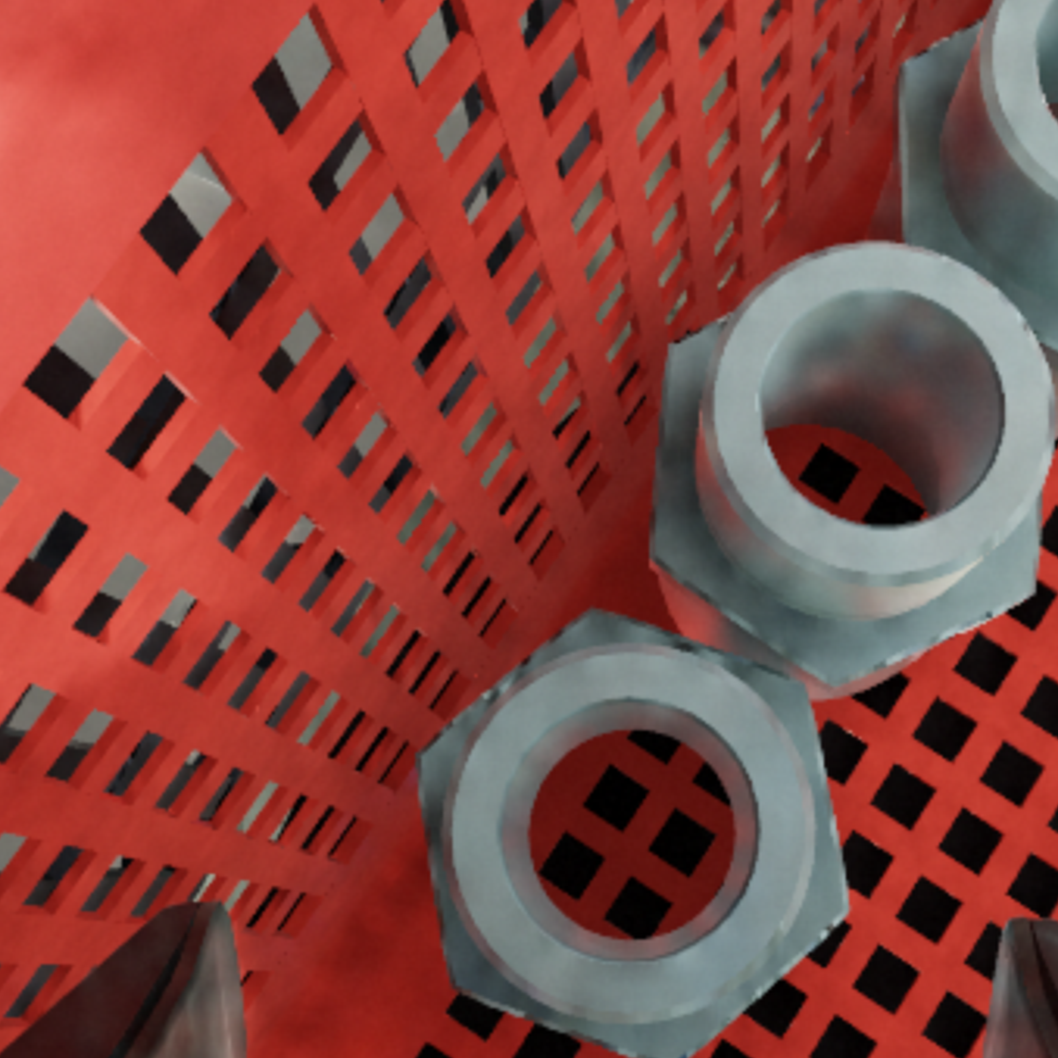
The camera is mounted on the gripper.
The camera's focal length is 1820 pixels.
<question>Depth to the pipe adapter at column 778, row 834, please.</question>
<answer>0.122 meters.</answer>
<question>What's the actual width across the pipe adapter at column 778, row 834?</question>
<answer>0.035 meters.</answer>
